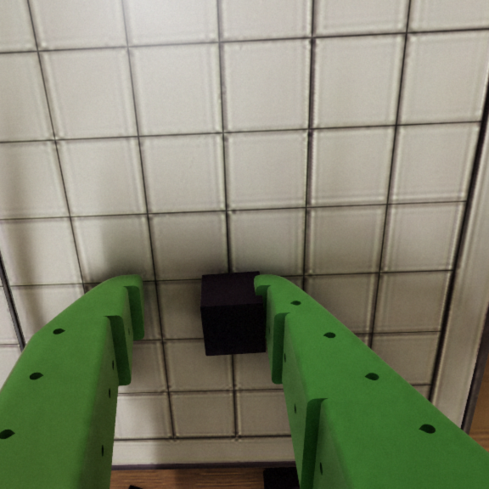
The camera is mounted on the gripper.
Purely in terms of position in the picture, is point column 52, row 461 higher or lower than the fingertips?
Lower.

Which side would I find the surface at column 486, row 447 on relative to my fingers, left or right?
Right.

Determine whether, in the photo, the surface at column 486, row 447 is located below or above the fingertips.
Below.

